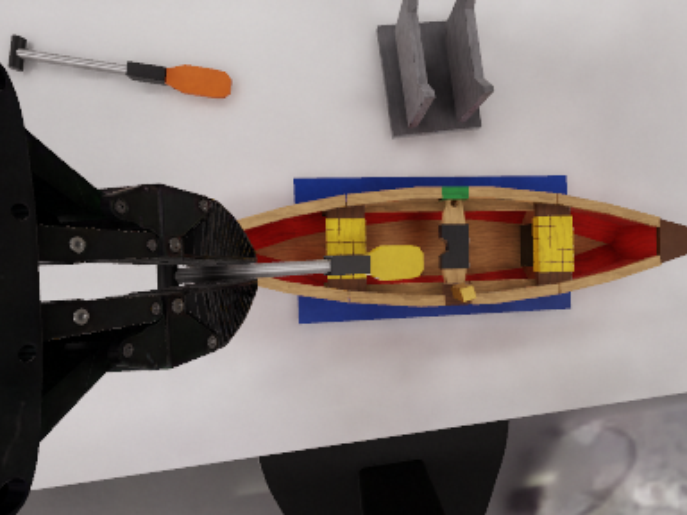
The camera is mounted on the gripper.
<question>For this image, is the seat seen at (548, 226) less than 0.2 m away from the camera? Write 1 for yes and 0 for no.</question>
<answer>0</answer>
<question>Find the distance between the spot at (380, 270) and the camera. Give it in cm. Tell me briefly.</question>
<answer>The spot at (380, 270) sits 25.5 cm from the camera.</answer>
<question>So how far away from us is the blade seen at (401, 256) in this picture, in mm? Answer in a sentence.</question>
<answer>In this image, the depth of the blade seen at (401, 256) is roughly 266 mm.</answer>
